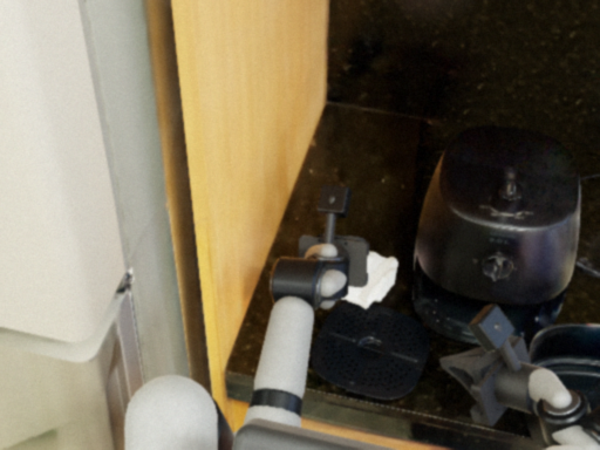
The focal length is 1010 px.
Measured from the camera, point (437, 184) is 135.1 cm away.
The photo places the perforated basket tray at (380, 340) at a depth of 146.5 cm.
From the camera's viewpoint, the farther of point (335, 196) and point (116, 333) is point (335, 196).
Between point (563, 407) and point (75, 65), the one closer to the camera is point (75, 65).
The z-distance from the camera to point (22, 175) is 93.5 cm.
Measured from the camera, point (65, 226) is 99.1 cm away.
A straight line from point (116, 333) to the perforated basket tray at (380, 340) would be 43.3 cm long.
